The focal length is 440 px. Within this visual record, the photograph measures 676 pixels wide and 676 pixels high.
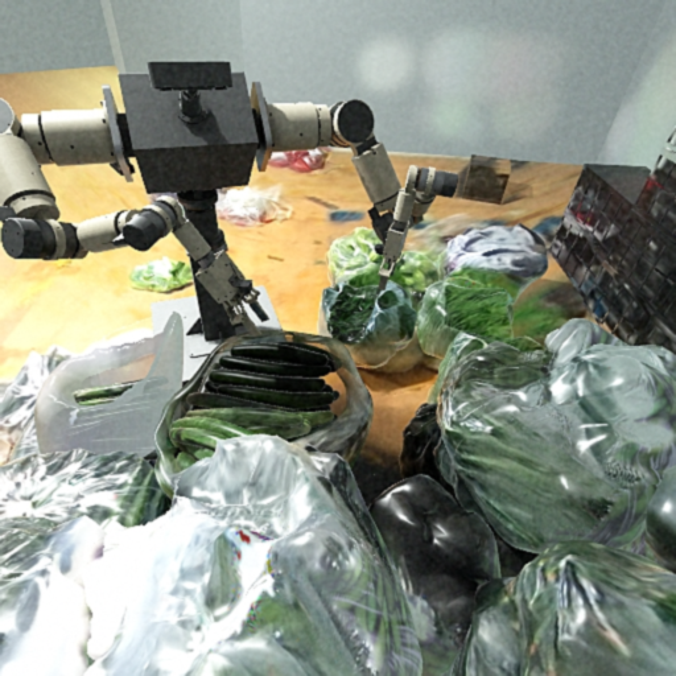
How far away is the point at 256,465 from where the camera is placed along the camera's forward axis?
788mm

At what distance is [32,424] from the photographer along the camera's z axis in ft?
4.36

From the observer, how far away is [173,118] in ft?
3.35

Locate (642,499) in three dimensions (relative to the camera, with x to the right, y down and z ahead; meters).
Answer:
(0.585, 0.311, 0.852)

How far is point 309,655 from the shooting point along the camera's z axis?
581mm

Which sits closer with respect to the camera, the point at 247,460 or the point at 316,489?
the point at 316,489

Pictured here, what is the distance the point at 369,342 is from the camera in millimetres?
1870

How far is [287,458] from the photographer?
2.557ft

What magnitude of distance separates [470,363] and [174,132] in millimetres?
879

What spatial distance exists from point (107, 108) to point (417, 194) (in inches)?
29.54

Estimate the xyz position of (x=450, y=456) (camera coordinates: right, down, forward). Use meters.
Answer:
(0.257, 0.269, 1.008)

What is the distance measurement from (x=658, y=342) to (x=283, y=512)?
2085 mm

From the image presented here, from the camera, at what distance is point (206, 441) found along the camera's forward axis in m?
0.88

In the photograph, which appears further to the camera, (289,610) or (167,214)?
(167,214)

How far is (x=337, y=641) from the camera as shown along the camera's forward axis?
600 millimetres

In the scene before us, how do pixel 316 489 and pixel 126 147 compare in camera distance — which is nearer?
pixel 316 489

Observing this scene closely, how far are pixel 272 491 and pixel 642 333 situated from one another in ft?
6.90
